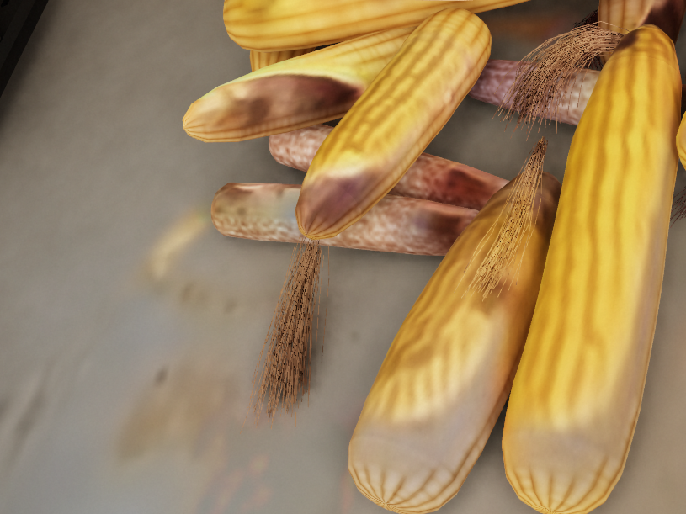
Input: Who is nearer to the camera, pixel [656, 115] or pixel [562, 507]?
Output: pixel [562, 507]
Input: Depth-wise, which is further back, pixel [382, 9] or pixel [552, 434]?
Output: Probably pixel [382, 9].
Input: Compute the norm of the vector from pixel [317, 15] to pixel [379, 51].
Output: About 39 millimeters.
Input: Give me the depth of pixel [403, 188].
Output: Close to 475 millimeters.
